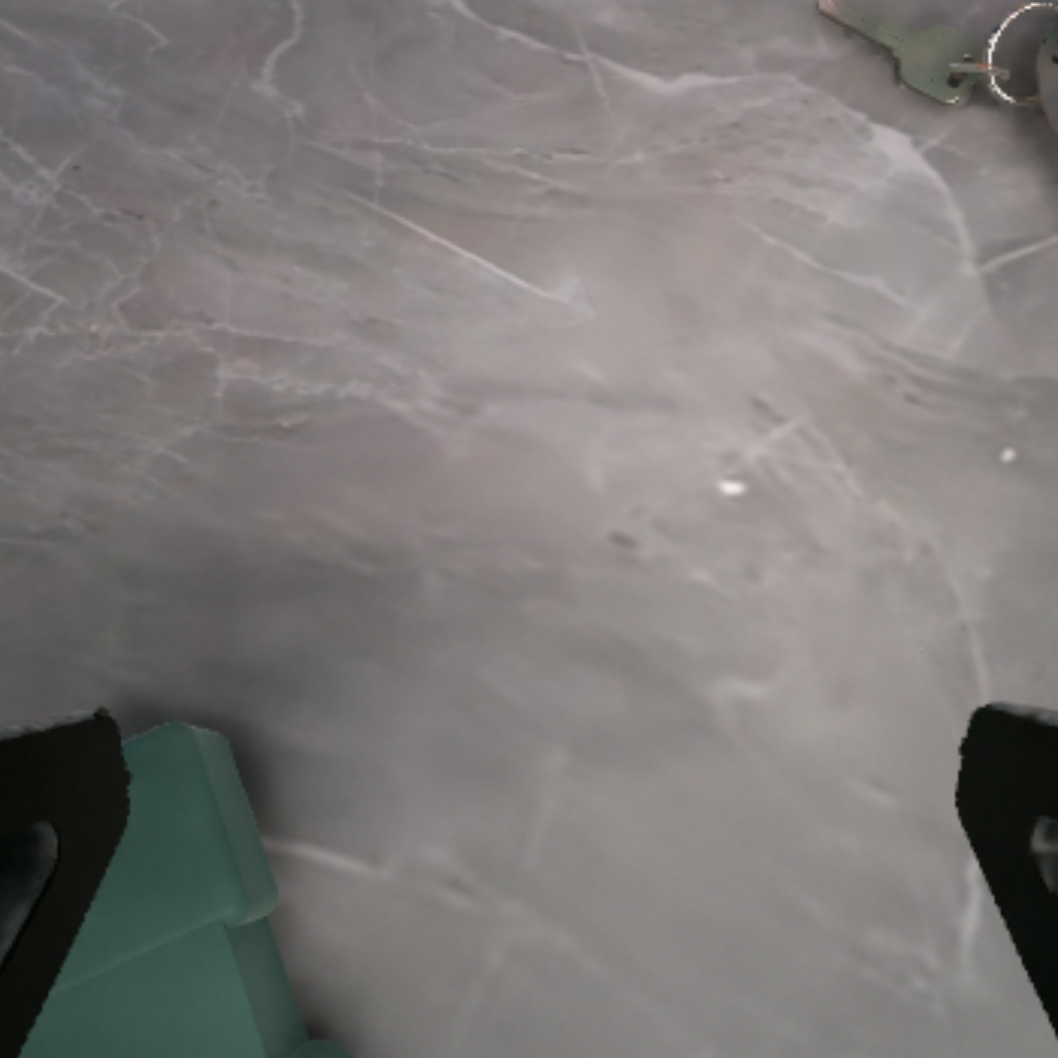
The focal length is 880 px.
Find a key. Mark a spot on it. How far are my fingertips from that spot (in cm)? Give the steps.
Where the fingertips would meet: pixel (543, 760), depth: about 9.6 cm
Key: pixel (929, 58), depth: about 24.7 cm
Ahead = object depth - fingertip depth = 24.7 - 9.6 = 15.1 cm
Right of the fingertips: about 11.0 cm
Down from the fingertips: about -16.3 cm
Straight-line distance = sqrt(ahead^2 + right^2 + down^2) = sqrt(15.1^2 + 11.0^2 + (-16.3)^2) = 24.8 cm
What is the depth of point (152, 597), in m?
0.202
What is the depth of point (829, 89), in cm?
24.9
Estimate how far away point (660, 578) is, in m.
0.206
